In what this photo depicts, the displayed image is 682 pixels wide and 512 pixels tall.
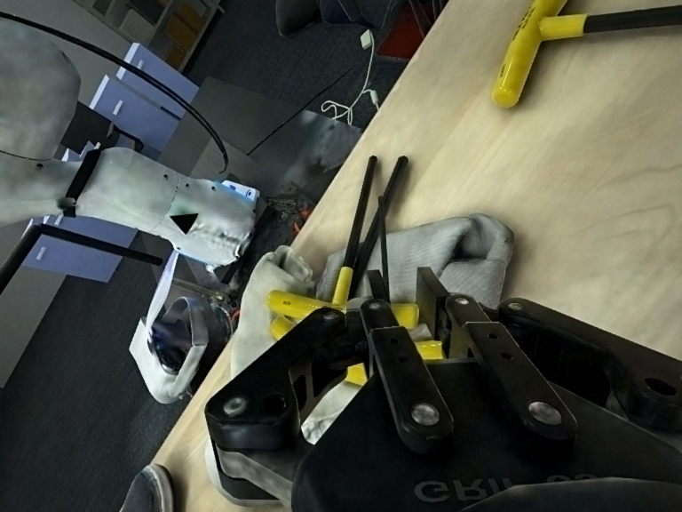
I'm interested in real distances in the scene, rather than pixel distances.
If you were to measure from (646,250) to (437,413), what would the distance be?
0.646ft

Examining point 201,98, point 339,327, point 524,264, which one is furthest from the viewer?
point 201,98

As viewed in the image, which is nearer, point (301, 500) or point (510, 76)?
point (301, 500)

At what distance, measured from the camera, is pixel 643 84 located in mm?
206

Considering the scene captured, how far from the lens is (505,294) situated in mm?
219

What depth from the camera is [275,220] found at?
1.961ft

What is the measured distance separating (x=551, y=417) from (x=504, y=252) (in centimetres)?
16.2

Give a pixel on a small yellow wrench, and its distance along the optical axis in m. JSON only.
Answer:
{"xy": [380, 204], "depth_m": 0.234}

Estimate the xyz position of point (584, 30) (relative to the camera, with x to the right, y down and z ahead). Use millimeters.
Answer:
(180, -166, 229)

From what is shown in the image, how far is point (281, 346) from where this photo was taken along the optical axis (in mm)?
100

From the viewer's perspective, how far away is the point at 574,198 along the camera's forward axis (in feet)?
0.693

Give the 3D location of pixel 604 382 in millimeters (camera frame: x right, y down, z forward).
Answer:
(84, 40, 99)

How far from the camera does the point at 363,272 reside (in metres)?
0.275

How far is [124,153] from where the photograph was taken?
0.440 meters

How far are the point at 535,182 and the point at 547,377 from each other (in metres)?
0.167

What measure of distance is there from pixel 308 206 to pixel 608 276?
1.428 feet

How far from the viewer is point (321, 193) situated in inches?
22.11

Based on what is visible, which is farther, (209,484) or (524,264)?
(209,484)
